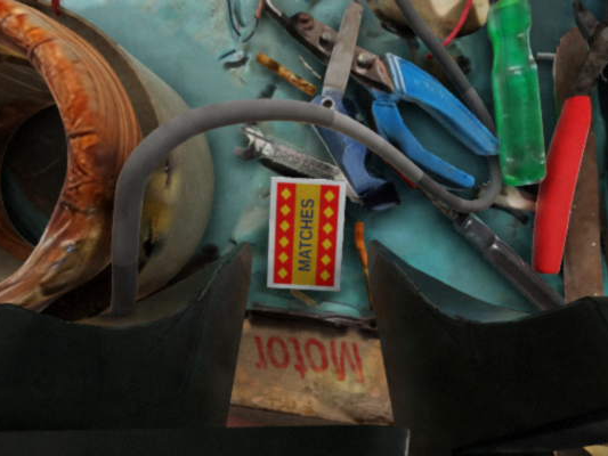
Measured point to point, the green handled screwdriver at x=507, y=73 and the point at x=431, y=245 are 3.2 in apart.
The green handled screwdriver at x=507, y=73 sits 5.8 in from the camera.
The blue handled wire stripper at x=383, y=70 and the orange brown sleeve scrap at x=273, y=66 are 2.0 in apart.
The grey cable at x=122, y=286 lies at a distance from the red handled pliers at x=559, y=179 of about 6.9 in.
Depth-wise, the red handled pliers at x=559, y=179 exceeds the grey cable at x=122, y=286 by 1.4 in.
Given the point at x=107, y=389 and the orange brown sleeve scrap at x=273, y=66, the farther one from the lens is the orange brown sleeve scrap at x=273, y=66.
Measured in 3D, the distance from the point at x=503, y=103 to the point at x=223, y=406 is 6.5 in.
The blue handled wire stripper at x=383, y=70 appears at a camera distance of 6.2 in.
